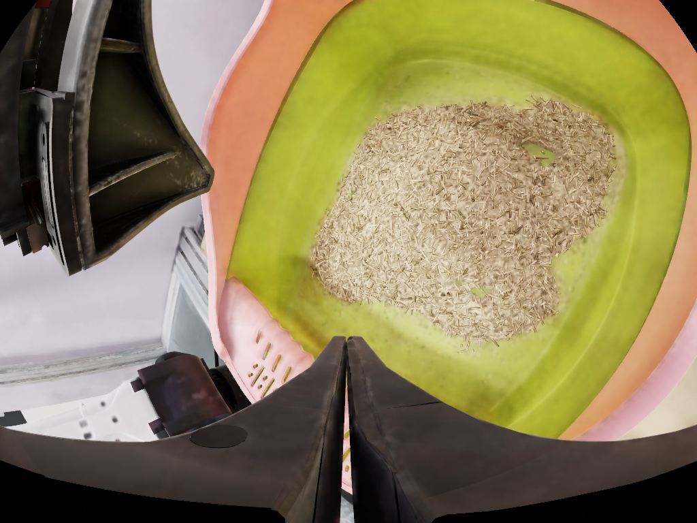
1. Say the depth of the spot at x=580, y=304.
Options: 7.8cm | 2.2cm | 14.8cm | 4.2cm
14.8cm
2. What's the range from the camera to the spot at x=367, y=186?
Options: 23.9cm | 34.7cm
23.9cm
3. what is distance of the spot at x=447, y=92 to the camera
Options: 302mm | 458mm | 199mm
199mm
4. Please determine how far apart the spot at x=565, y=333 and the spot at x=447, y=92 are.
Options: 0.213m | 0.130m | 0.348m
0.213m
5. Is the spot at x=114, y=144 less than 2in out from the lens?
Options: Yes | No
No
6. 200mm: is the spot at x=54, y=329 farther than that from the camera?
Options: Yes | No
Yes
